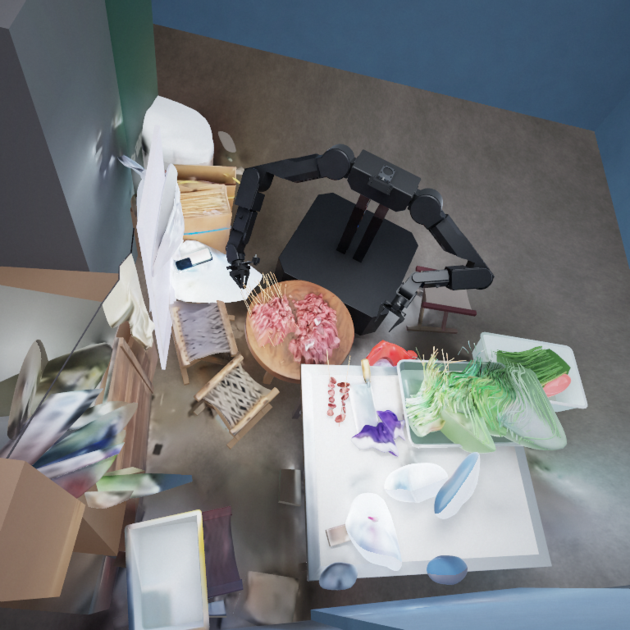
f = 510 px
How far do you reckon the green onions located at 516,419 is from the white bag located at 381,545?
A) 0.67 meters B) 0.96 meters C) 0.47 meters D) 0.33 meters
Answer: A
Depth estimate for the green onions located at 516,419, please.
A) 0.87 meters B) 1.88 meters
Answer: B
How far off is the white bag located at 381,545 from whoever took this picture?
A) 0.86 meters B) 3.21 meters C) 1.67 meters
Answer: C
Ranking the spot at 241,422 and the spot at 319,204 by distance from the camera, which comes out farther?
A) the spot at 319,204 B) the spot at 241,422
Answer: A
